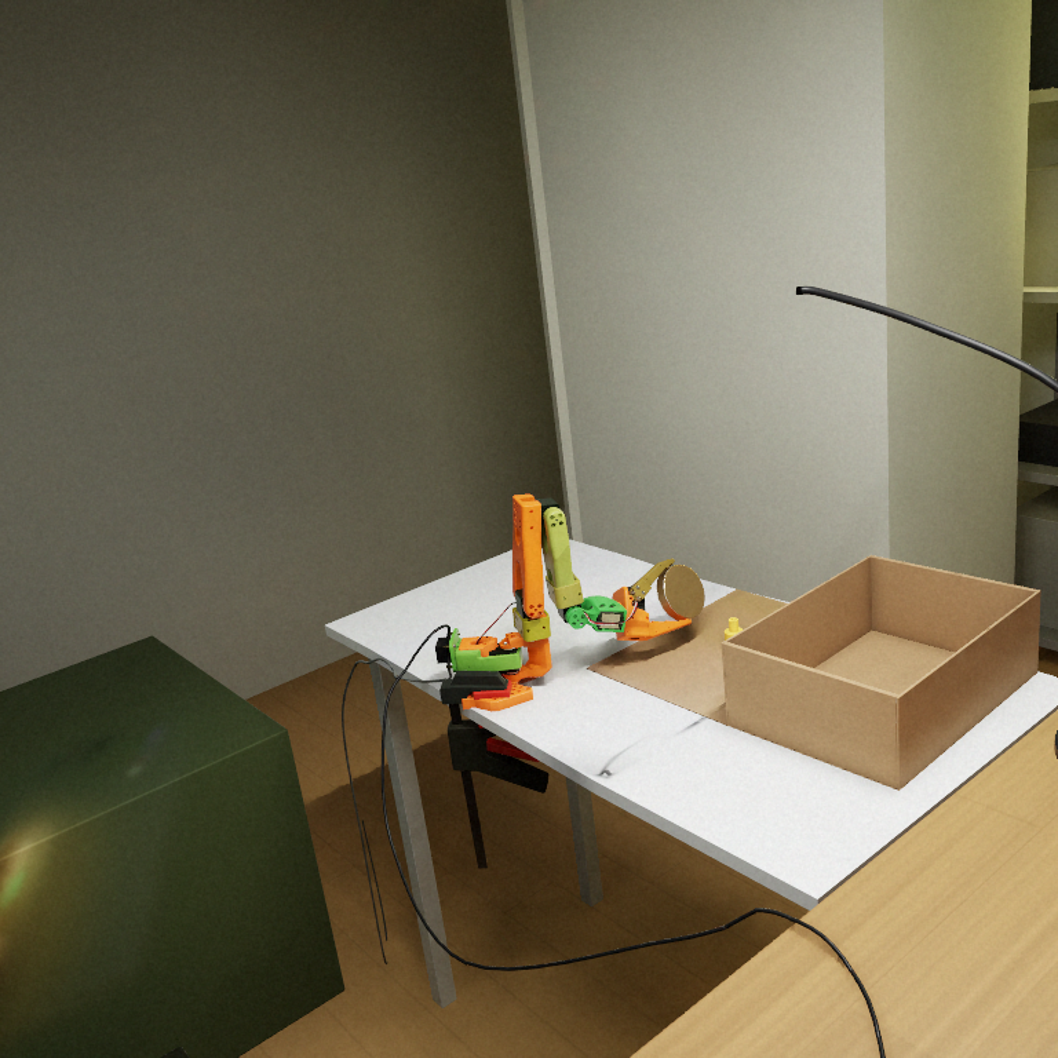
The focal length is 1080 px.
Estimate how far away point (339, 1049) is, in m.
1.819
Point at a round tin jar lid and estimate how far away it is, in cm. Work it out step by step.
Pixel: (675, 602)
Opposite edges: (675, 565), (685, 618)
Apparent span = √((685 − 675)² + (618 − 565)²) = 54 px
True span ≈ 7.1 cm
Distance from the camera = focal length × true span / apparent span = 1080 × 7.1 / 54 = 142.0 cm
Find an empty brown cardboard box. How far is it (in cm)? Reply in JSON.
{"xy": [843, 663], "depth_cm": 133.0}
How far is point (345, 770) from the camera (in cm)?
266.4
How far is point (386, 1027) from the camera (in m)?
1.853
